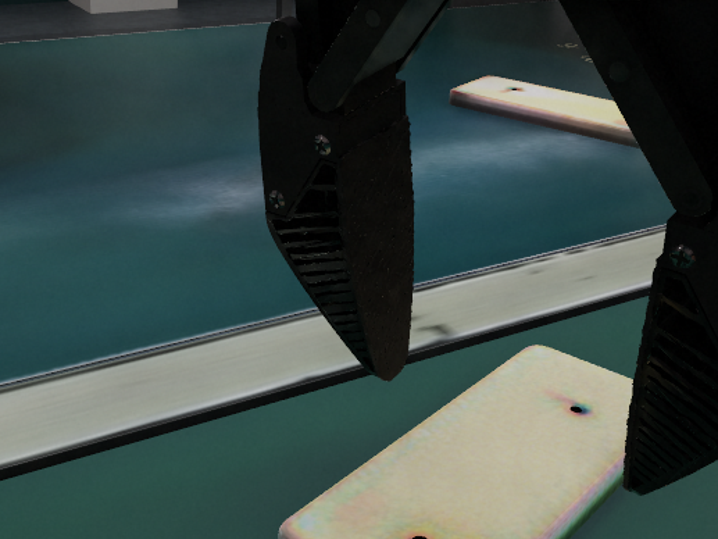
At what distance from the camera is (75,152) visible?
47.0 cm

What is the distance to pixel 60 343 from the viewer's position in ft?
1.015

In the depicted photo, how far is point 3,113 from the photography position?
0.517 meters

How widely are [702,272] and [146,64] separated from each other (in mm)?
494

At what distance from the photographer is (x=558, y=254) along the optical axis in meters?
0.392

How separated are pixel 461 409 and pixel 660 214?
0.200 metres

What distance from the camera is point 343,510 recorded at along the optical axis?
0.234 meters

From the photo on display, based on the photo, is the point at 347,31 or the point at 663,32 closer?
the point at 663,32

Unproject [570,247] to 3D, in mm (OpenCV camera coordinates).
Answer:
(82, -8, 399)

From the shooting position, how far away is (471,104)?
0.567 m

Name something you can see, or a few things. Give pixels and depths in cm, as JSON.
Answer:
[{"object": "cream phone back cover", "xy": [475, 485], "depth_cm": 24.6}]

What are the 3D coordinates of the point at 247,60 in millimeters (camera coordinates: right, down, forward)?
(-70, -131, 643)

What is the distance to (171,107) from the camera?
21.33 inches

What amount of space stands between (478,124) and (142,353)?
0.288m

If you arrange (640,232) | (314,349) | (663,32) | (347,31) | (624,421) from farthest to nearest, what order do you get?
(640,232) > (314,349) > (624,421) > (347,31) > (663,32)

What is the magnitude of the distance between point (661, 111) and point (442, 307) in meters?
0.179

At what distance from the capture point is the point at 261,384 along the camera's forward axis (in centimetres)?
29.4

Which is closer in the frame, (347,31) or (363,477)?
(347,31)
